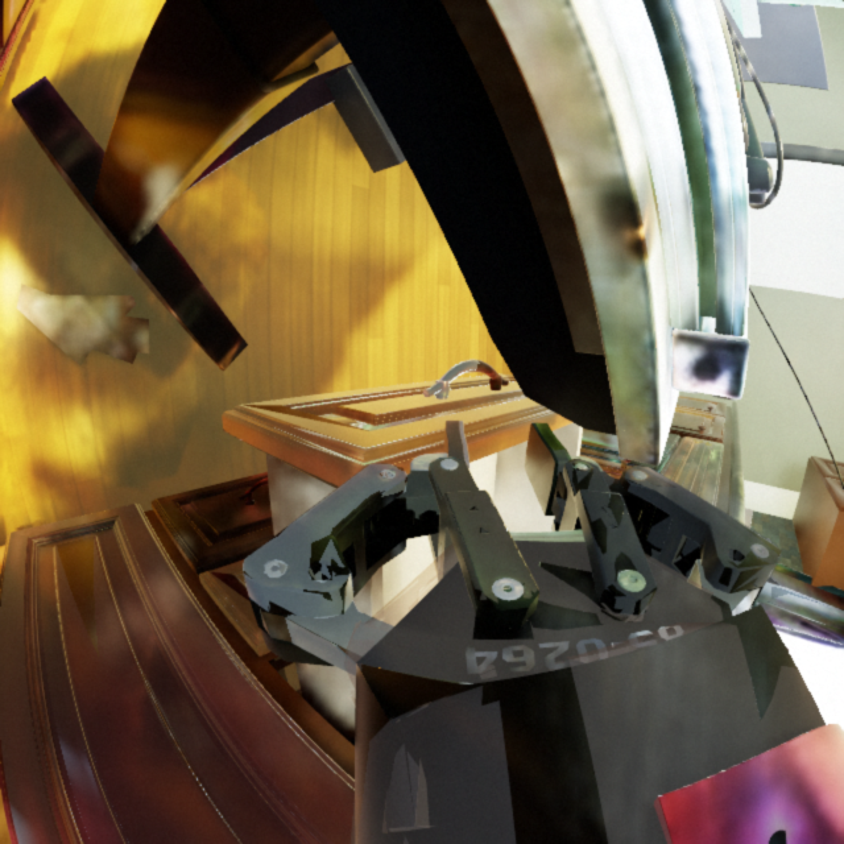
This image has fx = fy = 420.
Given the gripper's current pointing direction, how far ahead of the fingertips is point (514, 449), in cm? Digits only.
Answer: 28.8
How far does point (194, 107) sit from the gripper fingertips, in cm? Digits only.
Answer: 27.8
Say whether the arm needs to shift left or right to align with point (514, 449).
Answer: right
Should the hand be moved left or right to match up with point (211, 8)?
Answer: left
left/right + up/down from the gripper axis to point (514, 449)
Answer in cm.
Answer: 7.9 right, 14.3 down
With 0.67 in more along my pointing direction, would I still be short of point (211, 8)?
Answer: yes
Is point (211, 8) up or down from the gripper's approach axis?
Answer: up
